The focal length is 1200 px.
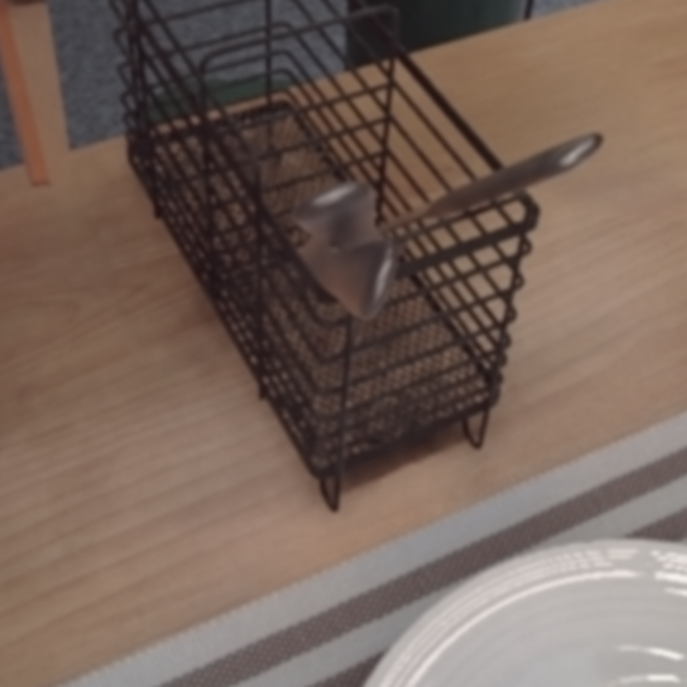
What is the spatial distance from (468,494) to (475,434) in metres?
0.028

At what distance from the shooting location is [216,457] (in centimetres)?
47.7

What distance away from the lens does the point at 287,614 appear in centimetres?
43.4

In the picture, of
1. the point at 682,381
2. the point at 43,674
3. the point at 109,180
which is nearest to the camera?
the point at 43,674

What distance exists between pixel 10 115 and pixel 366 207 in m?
1.323

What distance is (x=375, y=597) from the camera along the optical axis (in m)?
0.439

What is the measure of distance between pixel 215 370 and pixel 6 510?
0.322 ft

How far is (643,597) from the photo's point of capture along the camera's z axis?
0.407 metres

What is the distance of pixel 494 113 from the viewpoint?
616 mm

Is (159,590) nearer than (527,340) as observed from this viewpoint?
Yes

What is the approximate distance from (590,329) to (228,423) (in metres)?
0.163

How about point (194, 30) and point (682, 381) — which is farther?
point (194, 30)

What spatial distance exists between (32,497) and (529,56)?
357 millimetres

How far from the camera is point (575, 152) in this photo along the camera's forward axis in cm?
28.5

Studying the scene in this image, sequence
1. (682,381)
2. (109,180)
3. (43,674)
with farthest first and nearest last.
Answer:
(109,180), (682,381), (43,674)

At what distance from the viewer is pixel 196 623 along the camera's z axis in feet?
1.423

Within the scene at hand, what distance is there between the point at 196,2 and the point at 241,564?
1.370 m

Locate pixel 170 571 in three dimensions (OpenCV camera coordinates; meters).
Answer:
(-0.062, 0.082, 0.446)

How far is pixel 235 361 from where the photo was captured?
507 mm

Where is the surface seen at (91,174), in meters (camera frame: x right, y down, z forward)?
(-0.119, -0.080, 0.575)

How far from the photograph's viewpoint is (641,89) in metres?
0.634

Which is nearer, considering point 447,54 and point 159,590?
point 159,590

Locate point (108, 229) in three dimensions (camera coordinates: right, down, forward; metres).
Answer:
(-0.107, -0.052, 0.552)
